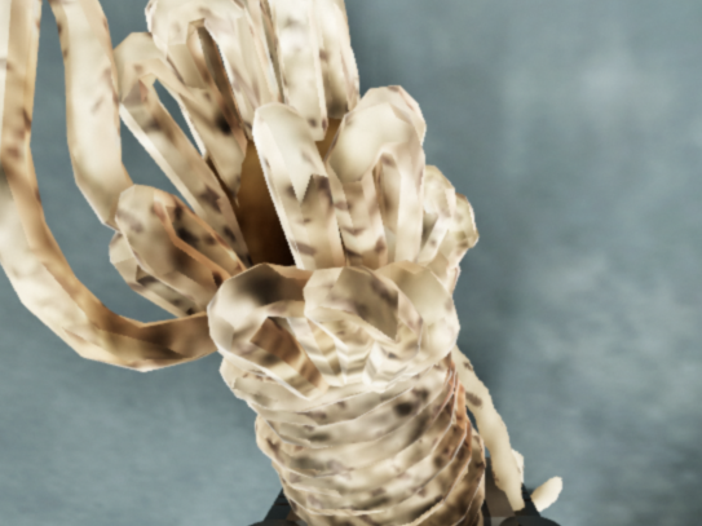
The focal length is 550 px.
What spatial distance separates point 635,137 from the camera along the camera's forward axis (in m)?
0.109

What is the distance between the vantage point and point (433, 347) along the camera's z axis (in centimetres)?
6.0

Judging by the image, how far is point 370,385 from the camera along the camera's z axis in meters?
0.074

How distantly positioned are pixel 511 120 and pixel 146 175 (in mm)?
77

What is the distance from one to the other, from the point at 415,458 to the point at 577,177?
6.7 centimetres

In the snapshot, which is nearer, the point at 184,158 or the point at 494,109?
the point at 184,158

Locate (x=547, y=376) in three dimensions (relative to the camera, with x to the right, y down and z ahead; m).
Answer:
(0.052, 0.030, 0.139)

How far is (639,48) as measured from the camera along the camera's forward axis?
0.333 ft

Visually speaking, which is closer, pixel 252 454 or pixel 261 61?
pixel 261 61

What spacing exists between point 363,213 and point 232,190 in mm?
25

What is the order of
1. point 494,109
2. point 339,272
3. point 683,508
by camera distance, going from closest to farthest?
point 339,272
point 494,109
point 683,508

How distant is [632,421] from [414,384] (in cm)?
9.2

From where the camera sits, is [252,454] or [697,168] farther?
[252,454]

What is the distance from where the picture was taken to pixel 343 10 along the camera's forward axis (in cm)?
7.5

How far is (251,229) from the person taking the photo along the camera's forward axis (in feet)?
0.268

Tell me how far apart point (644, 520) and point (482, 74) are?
148mm

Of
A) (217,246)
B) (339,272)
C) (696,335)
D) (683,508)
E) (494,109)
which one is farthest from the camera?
(683,508)

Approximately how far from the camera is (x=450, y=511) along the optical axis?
101mm

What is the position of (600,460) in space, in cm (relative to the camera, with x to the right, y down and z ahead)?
(7.3, 5.8, 15.2)

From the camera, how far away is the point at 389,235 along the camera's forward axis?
7.0 cm

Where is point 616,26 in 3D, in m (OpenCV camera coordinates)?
(0.049, -0.044, 0.100)

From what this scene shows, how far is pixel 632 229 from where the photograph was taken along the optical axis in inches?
4.65
